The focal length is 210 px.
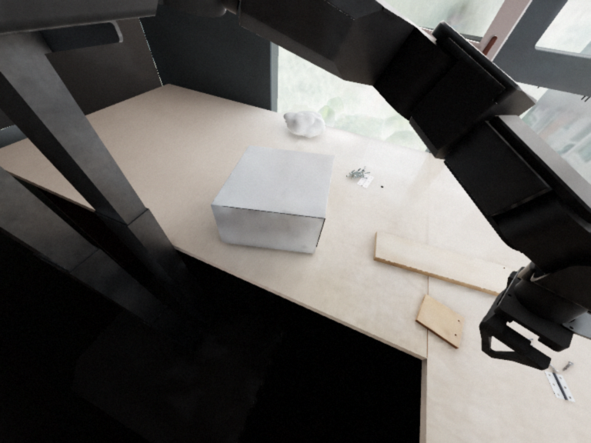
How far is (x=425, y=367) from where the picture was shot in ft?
1.248

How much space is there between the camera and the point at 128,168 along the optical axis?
0.649 m

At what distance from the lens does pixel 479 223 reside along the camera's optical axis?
621mm

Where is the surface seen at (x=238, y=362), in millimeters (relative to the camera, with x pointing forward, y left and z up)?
(757, 201, -502)

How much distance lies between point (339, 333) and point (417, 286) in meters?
0.743

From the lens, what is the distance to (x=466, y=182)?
28.4 centimetres

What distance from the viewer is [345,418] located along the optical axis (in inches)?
34.55

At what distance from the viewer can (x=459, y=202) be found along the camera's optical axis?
2.212 ft

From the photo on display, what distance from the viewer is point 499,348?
0.406 m

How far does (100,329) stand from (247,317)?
0.755 metres

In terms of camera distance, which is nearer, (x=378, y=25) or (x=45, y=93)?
(x=45, y=93)

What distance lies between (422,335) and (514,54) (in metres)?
0.810

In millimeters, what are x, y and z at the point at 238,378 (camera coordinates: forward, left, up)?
(729, 196, -536)

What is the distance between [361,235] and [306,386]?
0.794 m

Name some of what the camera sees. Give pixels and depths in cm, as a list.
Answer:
- white bag (306, 128): 81.7 cm
- small tan wood block (429, 314): 42.8 cm
- white box (278, 188): 45.0 cm
- long pale wooden strip (395, 248): 51.9 cm
- small hinge (563, 392): 36.5 cm

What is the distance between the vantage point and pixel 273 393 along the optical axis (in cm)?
90.9

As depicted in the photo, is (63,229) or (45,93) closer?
(45,93)

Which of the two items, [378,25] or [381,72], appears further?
[381,72]
